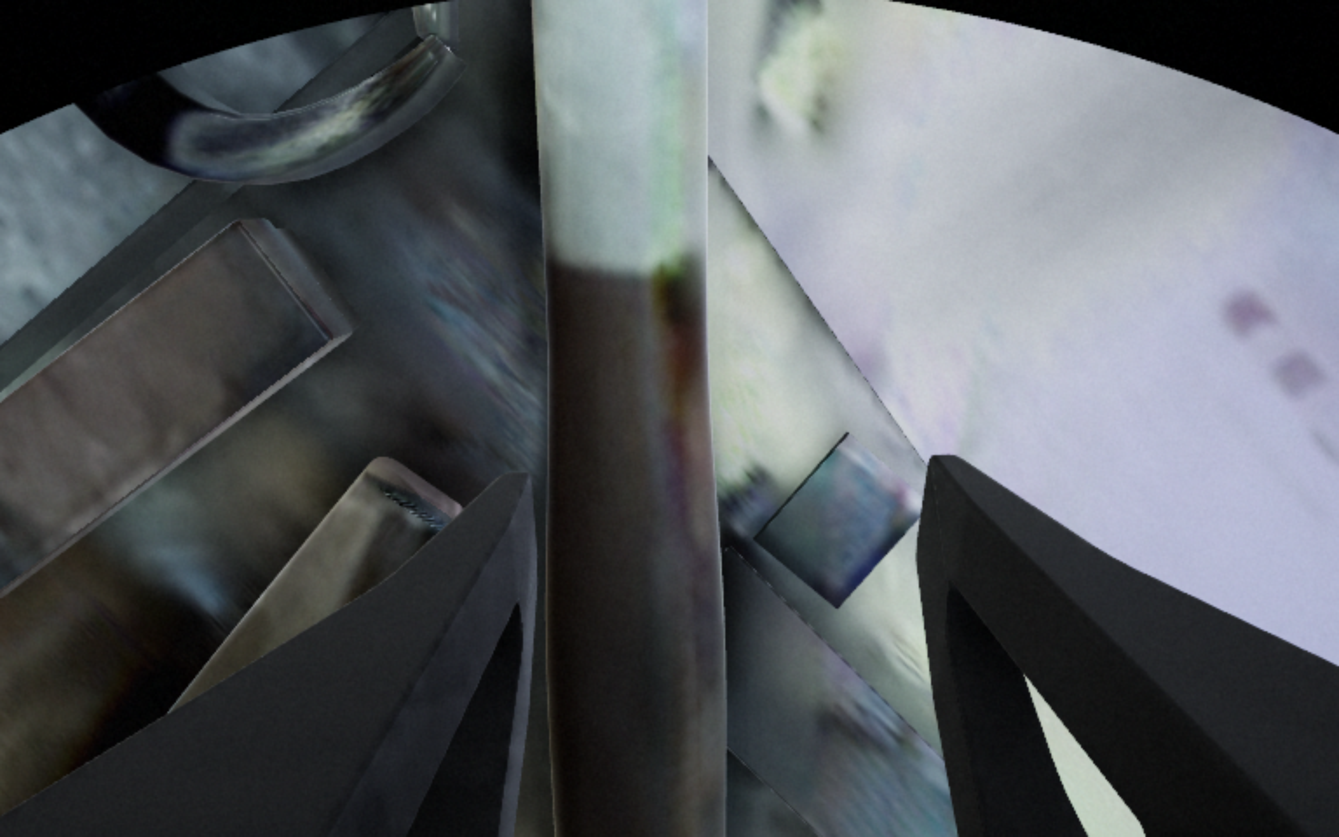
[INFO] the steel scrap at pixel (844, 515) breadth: 2.5 cm
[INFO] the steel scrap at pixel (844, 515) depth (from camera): 21.6 cm
